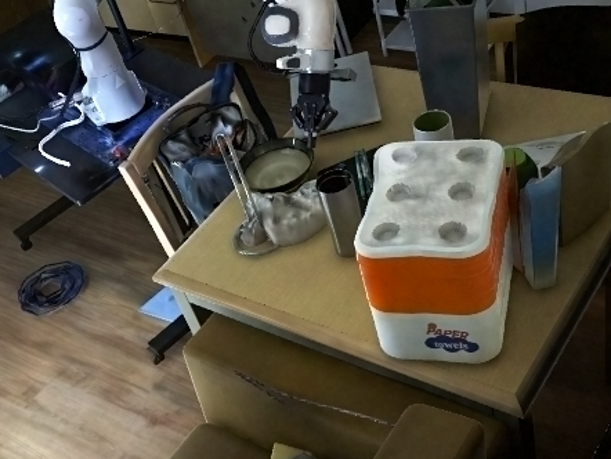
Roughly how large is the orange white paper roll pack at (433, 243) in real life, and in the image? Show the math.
Actual size ≈ 40.3 cm
Edges: (433, 141), (433, 359)
Apparent size = 359 - 141 = 218 px
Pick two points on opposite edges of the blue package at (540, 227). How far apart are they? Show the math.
Actual size ≈ 6.3 cm
Edges: (522, 227), (558, 227)
Apparent size = 558 - 522 = 36 px
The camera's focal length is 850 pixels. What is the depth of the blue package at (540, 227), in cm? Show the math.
Distance from the camera = focal length × actual size / apparent size = 850 × 6.3 / 36 = 148.8 cm
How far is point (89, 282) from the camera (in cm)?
327.9
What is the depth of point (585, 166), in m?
1.61
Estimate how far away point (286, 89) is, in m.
3.89
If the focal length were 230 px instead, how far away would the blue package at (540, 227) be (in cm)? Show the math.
Distance from the camera = focal length × actual size / apparent size = 230 × 6.3 / 36 = 40.2 cm
